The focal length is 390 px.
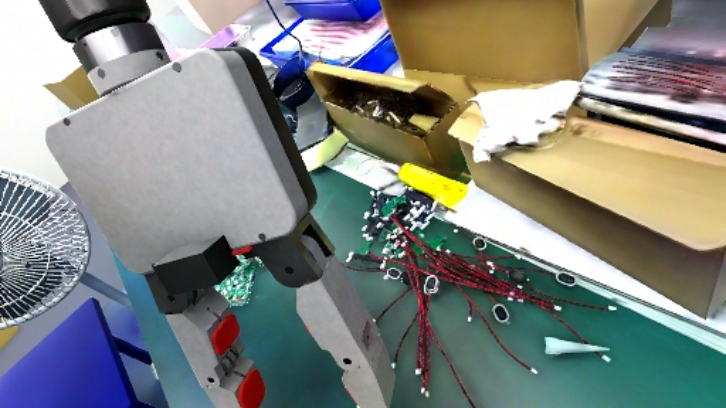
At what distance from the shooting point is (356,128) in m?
0.631

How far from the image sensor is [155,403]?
146.1 cm

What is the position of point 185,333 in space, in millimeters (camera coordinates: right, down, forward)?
(-133, 97, 293)

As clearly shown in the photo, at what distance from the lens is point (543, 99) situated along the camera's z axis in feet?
1.176

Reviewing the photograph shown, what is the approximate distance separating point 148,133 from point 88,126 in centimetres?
4.1

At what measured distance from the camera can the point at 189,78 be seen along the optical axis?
8.27 inches

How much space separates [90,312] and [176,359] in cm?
98.7

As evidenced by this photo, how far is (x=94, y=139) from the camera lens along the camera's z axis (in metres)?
0.240

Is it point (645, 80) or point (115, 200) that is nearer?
point (115, 200)

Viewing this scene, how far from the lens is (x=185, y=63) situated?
20.7 cm

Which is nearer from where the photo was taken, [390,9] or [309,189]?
[309,189]

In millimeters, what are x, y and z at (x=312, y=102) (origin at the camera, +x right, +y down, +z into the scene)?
(-93, -186, 720)

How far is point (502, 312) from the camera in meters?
0.367

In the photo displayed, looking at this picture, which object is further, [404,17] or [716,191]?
[404,17]

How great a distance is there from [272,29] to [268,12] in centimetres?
27.2

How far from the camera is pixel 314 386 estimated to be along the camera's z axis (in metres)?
0.409

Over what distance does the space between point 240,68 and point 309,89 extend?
0.524 metres
